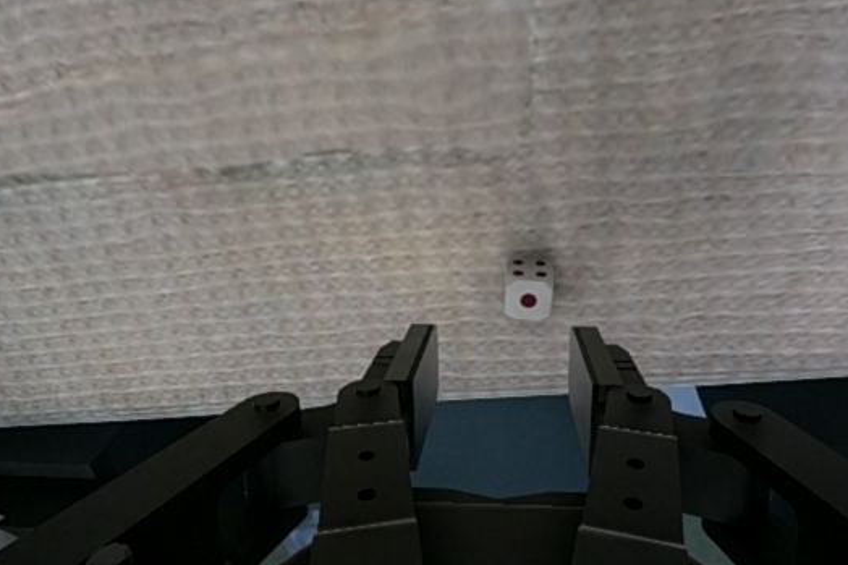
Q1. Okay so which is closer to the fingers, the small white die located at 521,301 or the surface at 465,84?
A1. Pretty sure it's the small white die located at 521,301.

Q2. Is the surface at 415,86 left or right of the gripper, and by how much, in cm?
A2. My estimate is 2.8 centimeters left.

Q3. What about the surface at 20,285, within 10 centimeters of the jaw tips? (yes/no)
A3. No

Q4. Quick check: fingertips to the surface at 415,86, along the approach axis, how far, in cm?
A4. 3.9 centimeters.

